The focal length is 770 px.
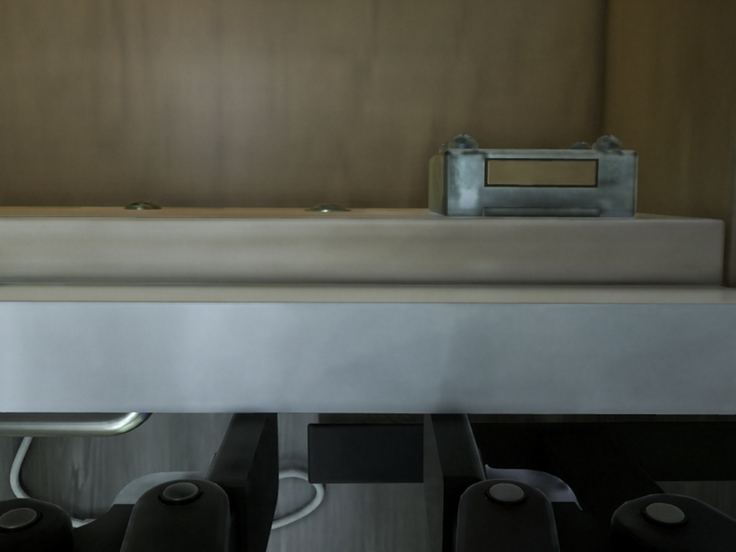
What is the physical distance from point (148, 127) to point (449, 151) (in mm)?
107

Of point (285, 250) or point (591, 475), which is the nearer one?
point (285, 250)

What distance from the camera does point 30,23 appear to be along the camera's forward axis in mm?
221

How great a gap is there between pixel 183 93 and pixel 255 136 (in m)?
0.02

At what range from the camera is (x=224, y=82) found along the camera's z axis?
22.3cm

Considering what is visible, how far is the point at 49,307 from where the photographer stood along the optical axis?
0.12m

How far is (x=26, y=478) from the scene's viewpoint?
0.97 meters

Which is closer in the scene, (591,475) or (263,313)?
(263,313)

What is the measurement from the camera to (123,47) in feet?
0.73

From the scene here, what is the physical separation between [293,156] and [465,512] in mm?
149

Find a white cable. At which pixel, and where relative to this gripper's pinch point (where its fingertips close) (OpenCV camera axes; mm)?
(14, 473), offset (-435, 213, 809)

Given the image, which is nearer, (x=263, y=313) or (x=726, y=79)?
(x=263, y=313)

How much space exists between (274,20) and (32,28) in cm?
7.0

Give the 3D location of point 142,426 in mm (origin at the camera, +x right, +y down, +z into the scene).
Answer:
(-283, 189, 965)

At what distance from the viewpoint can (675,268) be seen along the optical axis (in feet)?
0.48

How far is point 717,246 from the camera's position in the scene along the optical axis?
145mm

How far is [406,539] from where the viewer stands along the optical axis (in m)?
0.98

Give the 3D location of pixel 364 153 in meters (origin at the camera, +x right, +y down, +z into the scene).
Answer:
(-0.001, -0.036, 0.225)
